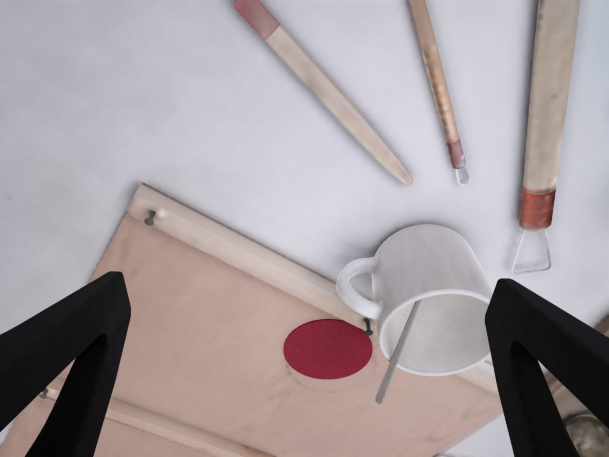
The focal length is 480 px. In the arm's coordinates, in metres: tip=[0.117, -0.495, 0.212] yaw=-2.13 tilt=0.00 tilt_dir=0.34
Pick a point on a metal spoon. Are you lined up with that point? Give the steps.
Metal spoon: pixel (389, 373)
Going straight down, the gripper lands at: (310, 39)
Error right in the image ≈ 0.068 m
Error up in the image ≈ -0.211 m
Image right, in the arm's axes = (cos(yaw), sin(yaw)) = (cos(-2.13), sin(-2.13)) = (-0.531, -0.848)
Image up, in the arm's axes = (-sin(yaw), cos(yaw)) = (0.848, -0.531)
Move = error right × image right + error up × image up = 0.068 × (-0.531, -0.848) + (-0.211) × (0.848, -0.531) = (-0.215, 0.054) m
New position = tip + move = (0.117, -0.495) + (-0.215, 0.054) = (-0.098, -0.441) m
Distance to move = √((-0.215)² + 0.054²) = 0.222 m
Lined up (within 0.02 m)? 0.222 ≥ 0.02, so no
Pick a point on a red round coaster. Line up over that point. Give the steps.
Red round coaster: pixel (343, 358)
Going straight down, the gripper lands at: (310, 39)
Error right in the image ≈ 0.047 m
Error up in the image ≈ -0.308 m
Image right, in the arm's axes = (cos(yaw), sin(yaw)) = (cos(-2.13), sin(-2.13)) = (-0.531, -0.848)
Image up, in the arm's axes = (-sin(yaw), cos(yaw)) = (0.848, -0.531)
Move = error right × image right + error up × image up = 0.047 × (-0.531, -0.848) + (-0.308) × (0.848, -0.531) = (-0.286, 0.124) m
New position = tip + move = (0.117, -0.495) + (-0.286, 0.124) = (-0.169, -0.371) m
Distance to move = √((-0.286)² + 0.124²) = 0.312 m
Lined up before moving (within 0.02 m)? 0.312 ≥ 0.02, so no
